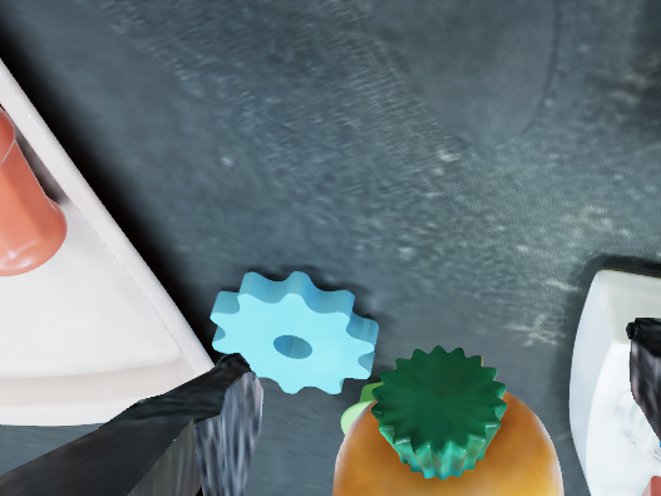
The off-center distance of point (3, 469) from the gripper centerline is 179mm to the left.
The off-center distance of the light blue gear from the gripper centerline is 44mm to the left.
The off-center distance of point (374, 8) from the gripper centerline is 10mm to the left.
